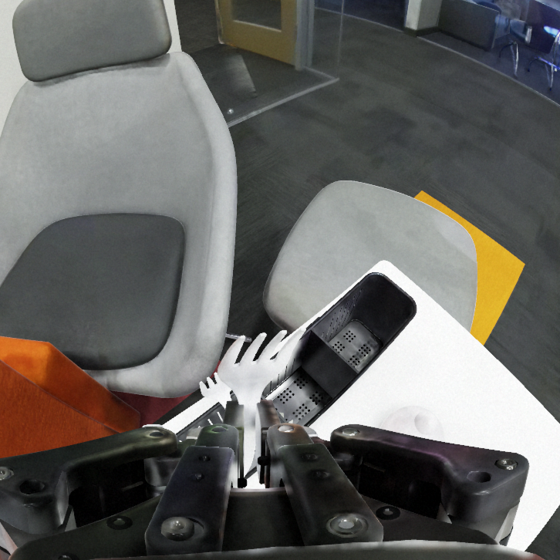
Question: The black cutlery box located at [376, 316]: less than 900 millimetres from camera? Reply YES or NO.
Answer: YES.

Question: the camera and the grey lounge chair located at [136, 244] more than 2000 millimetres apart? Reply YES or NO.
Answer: NO.

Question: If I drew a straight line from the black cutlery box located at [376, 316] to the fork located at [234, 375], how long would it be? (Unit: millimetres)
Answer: Approximately 288 millimetres.

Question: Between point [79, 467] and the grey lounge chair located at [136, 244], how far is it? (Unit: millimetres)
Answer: Approximately 849 millimetres.

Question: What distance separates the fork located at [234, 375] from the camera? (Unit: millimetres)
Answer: Approximately 129 millimetres.

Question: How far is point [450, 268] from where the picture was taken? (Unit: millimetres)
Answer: Approximately 820 millimetres.

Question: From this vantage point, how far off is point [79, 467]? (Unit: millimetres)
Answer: Approximately 67 millimetres.

